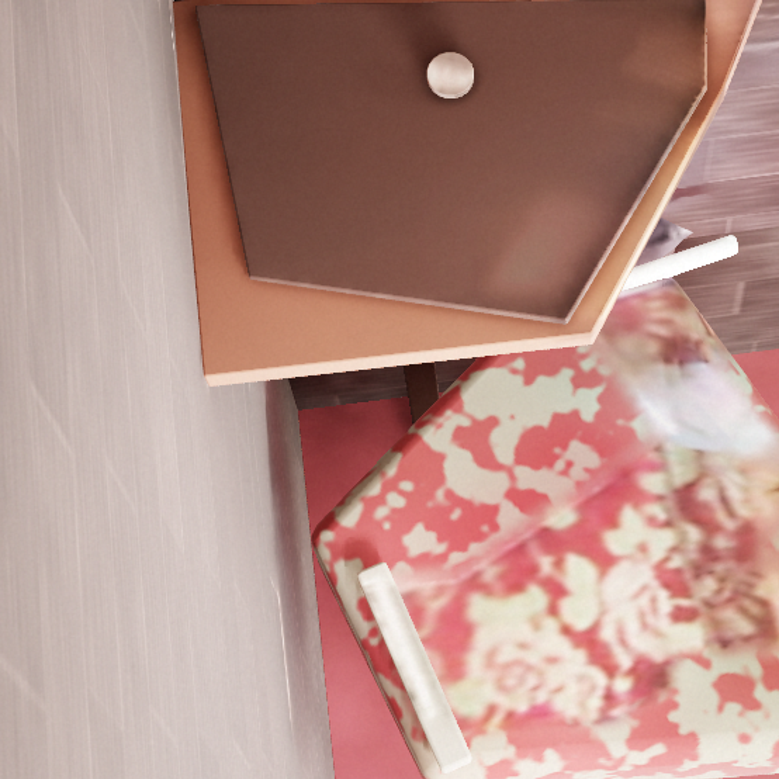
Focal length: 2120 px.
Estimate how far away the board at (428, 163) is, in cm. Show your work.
Actual size ≈ 39.9 cm
Edges: (226, 166), (663, 160)
Apparent size = √((663 − 226)² + (166 − 160)²) = 437 px
Distance from the camera = focal length × actual size ÷ apparent size = 2120 × 39.9 ÷ 437 = 193.6 cm
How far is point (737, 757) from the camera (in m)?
2.261
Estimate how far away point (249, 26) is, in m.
1.998
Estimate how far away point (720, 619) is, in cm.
230.1
